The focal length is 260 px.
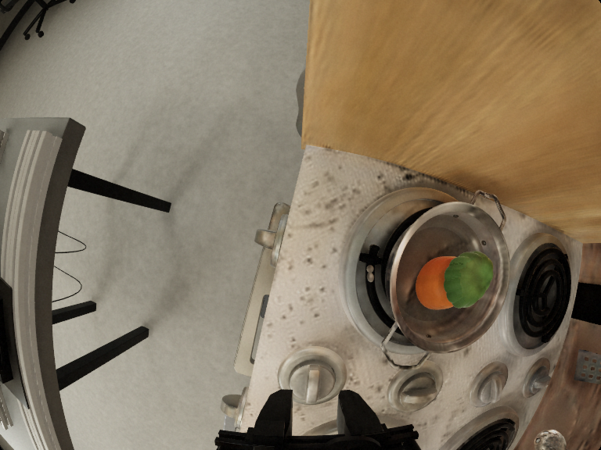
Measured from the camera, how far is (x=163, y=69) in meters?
0.83

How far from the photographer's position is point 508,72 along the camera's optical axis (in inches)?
2.45

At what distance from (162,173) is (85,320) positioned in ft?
2.32

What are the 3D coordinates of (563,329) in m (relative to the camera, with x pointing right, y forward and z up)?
(0.336, 0.185, -0.134)

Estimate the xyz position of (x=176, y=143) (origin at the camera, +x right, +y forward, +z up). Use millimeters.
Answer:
(-438, 807, 289)

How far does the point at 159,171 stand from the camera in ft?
2.62

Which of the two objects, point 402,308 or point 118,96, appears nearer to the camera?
point 402,308

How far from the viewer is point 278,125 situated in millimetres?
817

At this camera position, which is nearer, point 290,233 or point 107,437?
point 290,233

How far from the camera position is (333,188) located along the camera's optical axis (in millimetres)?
191

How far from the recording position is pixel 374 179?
192mm

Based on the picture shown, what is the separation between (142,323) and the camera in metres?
0.76

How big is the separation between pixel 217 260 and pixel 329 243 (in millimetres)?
666

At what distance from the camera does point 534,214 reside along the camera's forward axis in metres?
0.18

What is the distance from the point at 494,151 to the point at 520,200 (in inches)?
3.66

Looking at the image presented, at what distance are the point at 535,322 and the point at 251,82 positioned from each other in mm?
993

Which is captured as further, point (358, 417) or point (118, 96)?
point (118, 96)
